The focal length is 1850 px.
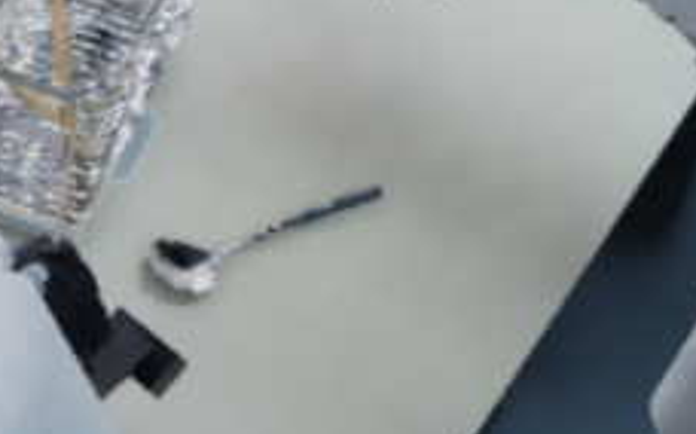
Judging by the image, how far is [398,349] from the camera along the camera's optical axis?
112.3 centimetres

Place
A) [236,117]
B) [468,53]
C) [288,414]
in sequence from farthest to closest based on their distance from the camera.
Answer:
[468,53], [236,117], [288,414]

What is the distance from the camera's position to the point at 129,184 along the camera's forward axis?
115.5 centimetres

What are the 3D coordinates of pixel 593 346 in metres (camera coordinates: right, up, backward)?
(0.283, -0.150, -2.152)

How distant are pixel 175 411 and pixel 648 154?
401 mm

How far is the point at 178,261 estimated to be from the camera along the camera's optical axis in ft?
3.685

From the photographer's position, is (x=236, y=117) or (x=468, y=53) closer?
(x=236, y=117)

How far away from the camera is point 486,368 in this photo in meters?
1.129

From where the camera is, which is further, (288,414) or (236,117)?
(236,117)

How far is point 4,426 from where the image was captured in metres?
0.649

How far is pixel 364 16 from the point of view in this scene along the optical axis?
1.295 m

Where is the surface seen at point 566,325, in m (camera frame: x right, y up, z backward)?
(0.253, -0.126, -2.163)

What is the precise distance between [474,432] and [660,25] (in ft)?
1.316

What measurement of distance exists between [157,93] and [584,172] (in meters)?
0.291

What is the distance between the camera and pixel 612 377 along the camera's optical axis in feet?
6.991

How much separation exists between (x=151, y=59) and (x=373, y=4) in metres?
0.245

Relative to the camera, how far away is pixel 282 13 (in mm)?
1279

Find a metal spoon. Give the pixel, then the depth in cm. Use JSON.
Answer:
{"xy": [181, 267], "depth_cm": 112.2}
